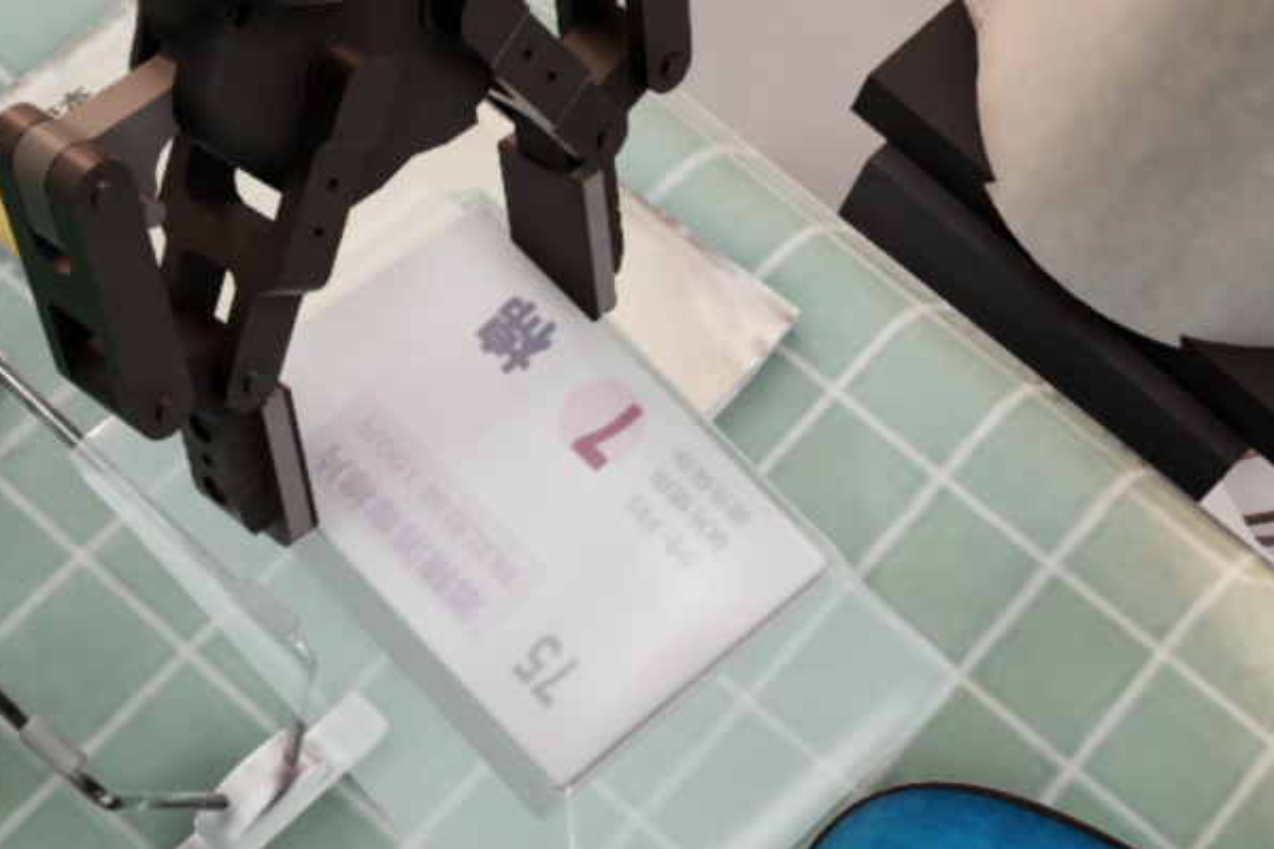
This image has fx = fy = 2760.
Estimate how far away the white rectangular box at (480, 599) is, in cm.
53.8
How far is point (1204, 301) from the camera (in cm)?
78.9
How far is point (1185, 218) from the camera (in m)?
0.77
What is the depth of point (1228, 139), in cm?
74.5
